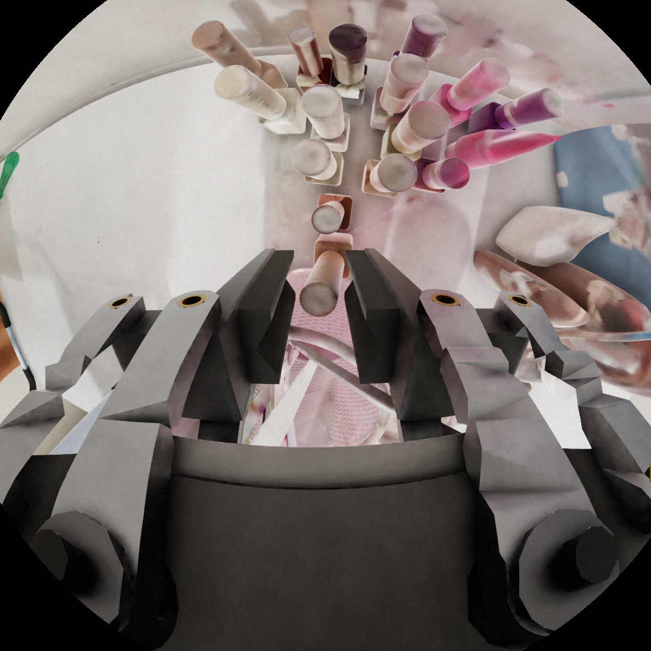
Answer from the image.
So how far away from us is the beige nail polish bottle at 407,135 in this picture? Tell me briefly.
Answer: Around 3.2in.
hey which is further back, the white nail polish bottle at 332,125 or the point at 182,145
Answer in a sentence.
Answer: I'd go with the point at 182,145.
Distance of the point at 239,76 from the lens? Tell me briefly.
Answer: Roughly 2.4in from the viewpoint.
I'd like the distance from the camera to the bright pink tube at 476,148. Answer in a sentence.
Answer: It's roughly 3.6in from the lens.
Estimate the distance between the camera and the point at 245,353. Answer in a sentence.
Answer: That's 2.5in.
